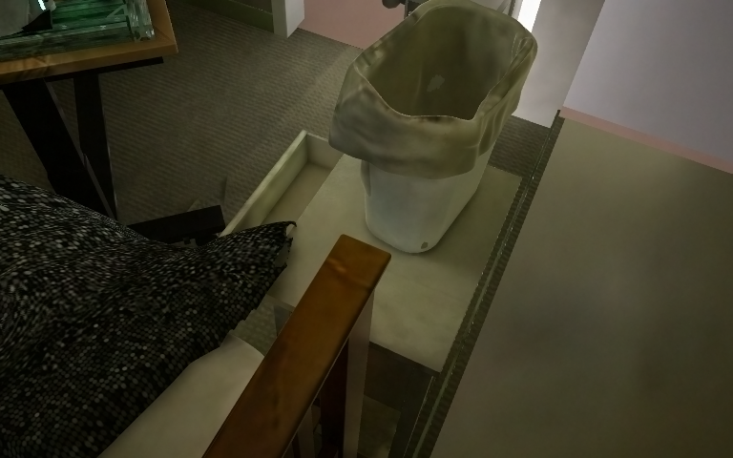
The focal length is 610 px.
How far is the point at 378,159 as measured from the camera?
2.513ft

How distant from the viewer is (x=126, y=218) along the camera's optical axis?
178.9 centimetres

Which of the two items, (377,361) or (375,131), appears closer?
(375,131)

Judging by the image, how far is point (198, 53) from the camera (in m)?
2.257

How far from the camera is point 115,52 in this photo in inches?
45.36

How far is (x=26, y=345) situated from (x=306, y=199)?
0.530 meters

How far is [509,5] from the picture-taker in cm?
167.2

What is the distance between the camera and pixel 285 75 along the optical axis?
2211 millimetres

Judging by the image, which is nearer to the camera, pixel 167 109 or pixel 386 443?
pixel 386 443

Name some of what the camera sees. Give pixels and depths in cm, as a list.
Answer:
- lined bin (450, 83): 95.6 cm

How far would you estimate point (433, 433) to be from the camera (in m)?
1.461

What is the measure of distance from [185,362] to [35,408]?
16.6 centimetres

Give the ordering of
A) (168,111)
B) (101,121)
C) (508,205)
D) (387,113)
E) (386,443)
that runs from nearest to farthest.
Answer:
1. (387,113)
2. (508,205)
3. (386,443)
4. (101,121)
5. (168,111)

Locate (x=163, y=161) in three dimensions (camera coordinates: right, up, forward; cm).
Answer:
(-64.0, 21.2, 193.1)

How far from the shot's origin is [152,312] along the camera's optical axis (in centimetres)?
76.8

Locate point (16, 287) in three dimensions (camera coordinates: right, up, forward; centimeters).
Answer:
(-44.1, -7.4, 77.0)

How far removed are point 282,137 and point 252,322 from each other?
0.684 m

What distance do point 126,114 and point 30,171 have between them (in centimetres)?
35.1
